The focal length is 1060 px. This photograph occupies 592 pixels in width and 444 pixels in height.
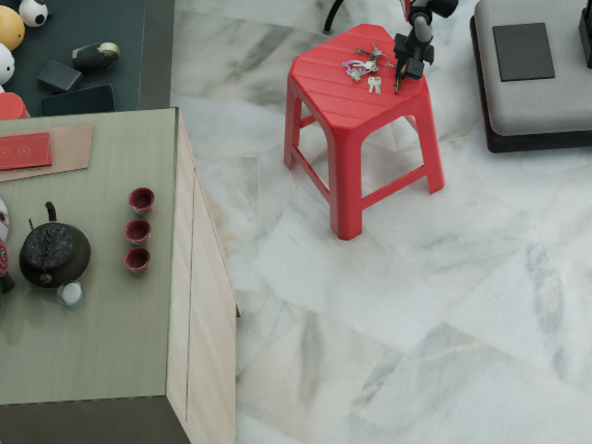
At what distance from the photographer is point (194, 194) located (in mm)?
2198

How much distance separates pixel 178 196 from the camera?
2.011m

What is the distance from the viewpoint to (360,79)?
2.648m

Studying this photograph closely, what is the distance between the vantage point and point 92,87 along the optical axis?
2.524 metres

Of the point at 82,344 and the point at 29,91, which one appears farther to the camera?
the point at 29,91

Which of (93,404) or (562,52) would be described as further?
(562,52)

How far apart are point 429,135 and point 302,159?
36.8 centimetres

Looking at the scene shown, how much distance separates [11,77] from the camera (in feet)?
8.504

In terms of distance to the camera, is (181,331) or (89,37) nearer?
(181,331)

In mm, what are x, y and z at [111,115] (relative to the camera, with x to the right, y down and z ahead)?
(-363, -209, 2077)

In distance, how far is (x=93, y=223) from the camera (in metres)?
1.952

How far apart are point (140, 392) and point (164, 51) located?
4.501ft

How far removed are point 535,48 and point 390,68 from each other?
532 mm

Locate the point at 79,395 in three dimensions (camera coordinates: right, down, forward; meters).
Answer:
(-0.363, 0.291, 1.781)

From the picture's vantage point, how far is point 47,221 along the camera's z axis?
196.4 centimetres

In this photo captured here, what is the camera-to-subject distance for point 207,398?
2.204m

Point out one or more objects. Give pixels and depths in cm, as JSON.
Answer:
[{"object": "red plastic stool", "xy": [311, 71], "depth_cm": 268.7}, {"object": "light brown rectangle", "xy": [75, 140], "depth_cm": 204.9}]

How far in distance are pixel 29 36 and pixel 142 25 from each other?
28.8 centimetres
